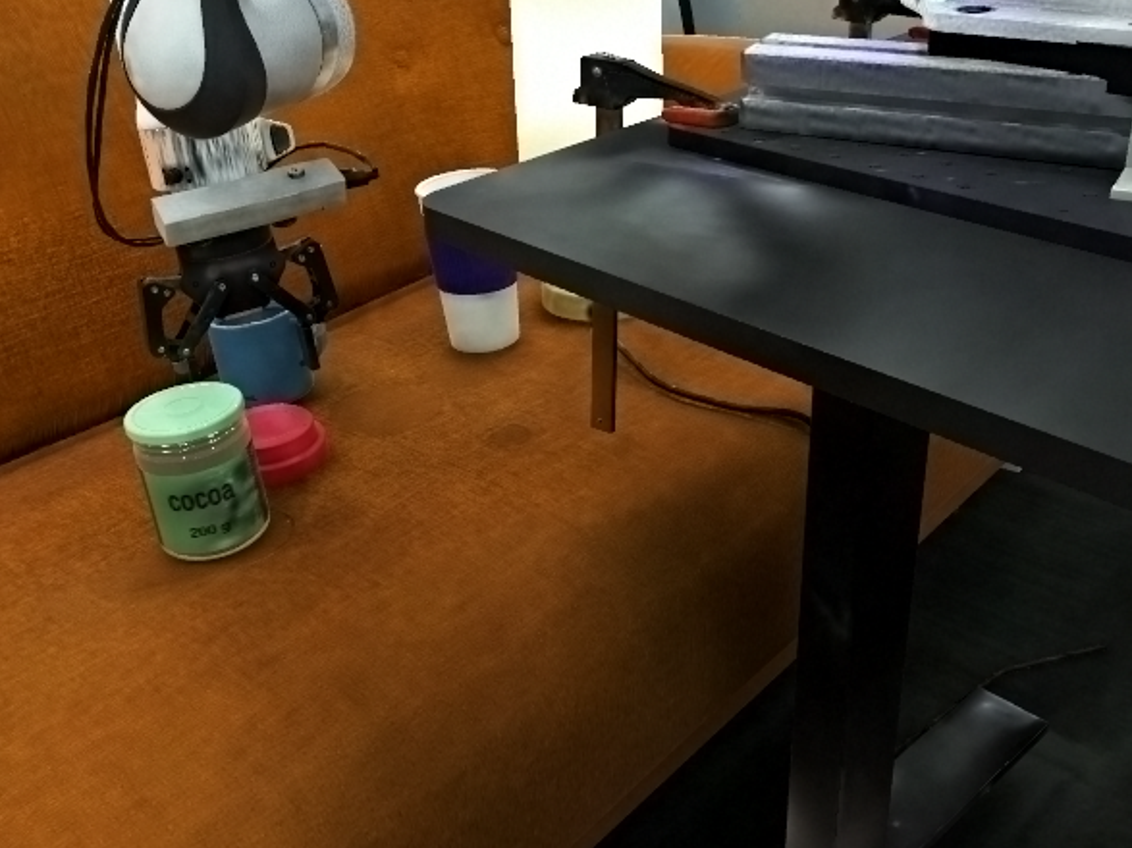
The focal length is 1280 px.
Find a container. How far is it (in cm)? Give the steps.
Pixel: (220, 502)
Endpoints: (148, 505), (261, 476)
Apparent size = sqrt((261 - 148)^2 + (505 - 476)^2) = 117 px
True size ≈ 8.3 cm
Distance = focal length * true size / apparent size = 1280 * 8.3 / 117 = 90.8 cm
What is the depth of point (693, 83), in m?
1.62
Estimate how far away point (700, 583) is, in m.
0.96
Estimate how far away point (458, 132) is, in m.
1.44
